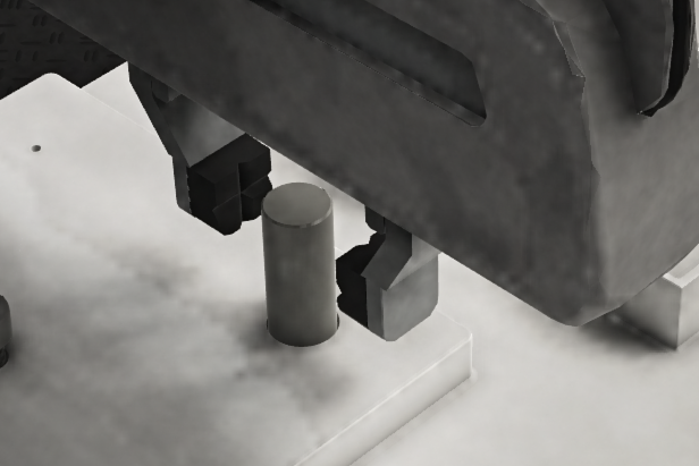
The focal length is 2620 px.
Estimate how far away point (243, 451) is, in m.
0.58
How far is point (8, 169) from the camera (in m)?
0.66
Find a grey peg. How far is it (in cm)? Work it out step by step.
Pixel: (304, 225)
Opposite edges: (296, 182), (302, 346)
Span in pixels = √((302 − 296)² + (346 − 182)²) = 164 px
Physical span ≈ 3.9 cm
Depth = focal length × physical span / span in pixels = 2620 × 3.9 / 164 = 62.3 cm
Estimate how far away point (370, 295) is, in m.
0.57
